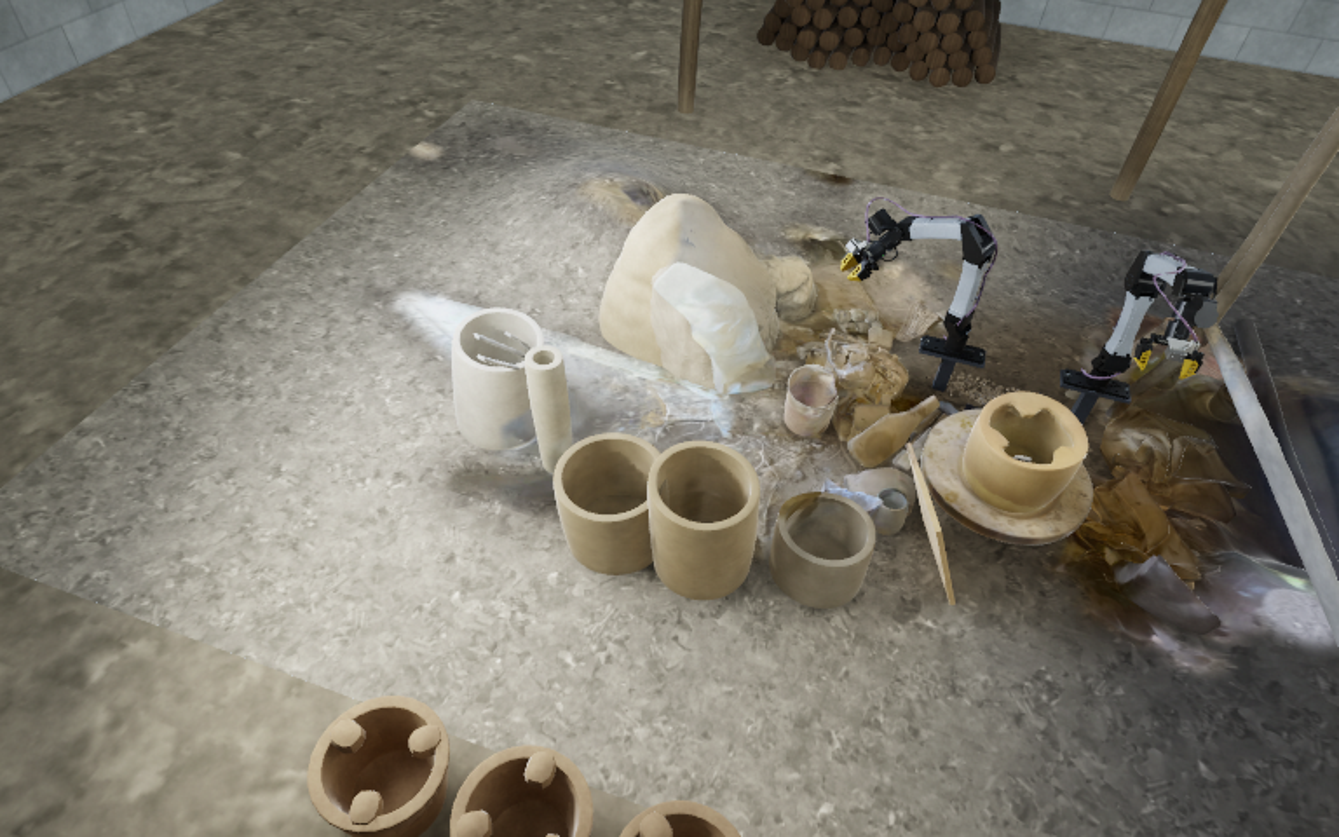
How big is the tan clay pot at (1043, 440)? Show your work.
Actual span ≈ 33.2 cm
Edge pixels: (996, 507), (1051, 397)
Apparent span = √((1051 - 996)² + (507 - 397)²) = 123 px
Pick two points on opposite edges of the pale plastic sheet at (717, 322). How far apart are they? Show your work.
Actual span ≈ 48.8 cm
Edge pixels: (681, 263), (759, 390)
Apparent span = √((759 - 681)² + (390 - 263)²) = 149 px
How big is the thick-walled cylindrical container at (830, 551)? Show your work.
Actual span ≈ 30.9 cm
Edge pixels: (807, 606), (835, 493)
Apparent span = √((835 - 807)² + (606 - 493)²) = 116 px
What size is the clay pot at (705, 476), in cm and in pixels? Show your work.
Actual span ≈ 43.1 cm
Edge pixels: (703, 441), (703, 599)
Apparent span = 599 - 441 = 158 px
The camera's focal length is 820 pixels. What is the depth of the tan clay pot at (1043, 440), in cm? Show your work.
Depth = focal length · actual span / apparent span = 820 · 33.2 / 123 = 221.3 cm
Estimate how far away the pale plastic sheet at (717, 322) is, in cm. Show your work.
Depth = focal length · actual span / apparent span = 820 · 48.8 / 149 = 268.6 cm
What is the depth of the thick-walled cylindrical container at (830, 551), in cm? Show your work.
Depth = focal length · actual span / apparent span = 820 · 30.9 / 116 = 218.4 cm
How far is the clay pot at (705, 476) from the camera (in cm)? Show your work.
Depth = focal length · actual span / apparent span = 820 · 43.1 / 158 = 223.7 cm
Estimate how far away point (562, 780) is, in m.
1.699
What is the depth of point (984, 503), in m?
2.236
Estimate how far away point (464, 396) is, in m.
2.400
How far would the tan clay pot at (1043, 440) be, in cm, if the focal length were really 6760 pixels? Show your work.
Depth = focal length · actual span / apparent span = 6760 · 33.2 / 123 = 1824.7 cm
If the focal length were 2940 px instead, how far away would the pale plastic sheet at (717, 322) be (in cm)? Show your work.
Depth = focal length · actual span / apparent span = 2940 · 48.8 / 149 = 962.9 cm
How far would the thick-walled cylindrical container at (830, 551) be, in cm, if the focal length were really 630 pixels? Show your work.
Depth = focal length · actual span / apparent span = 630 · 30.9 / 116 = 167.8 cm
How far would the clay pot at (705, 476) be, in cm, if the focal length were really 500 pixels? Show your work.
Depth = focal length · actual span / apparent span = 500 · 43.1 / 158 = 136.4 cm
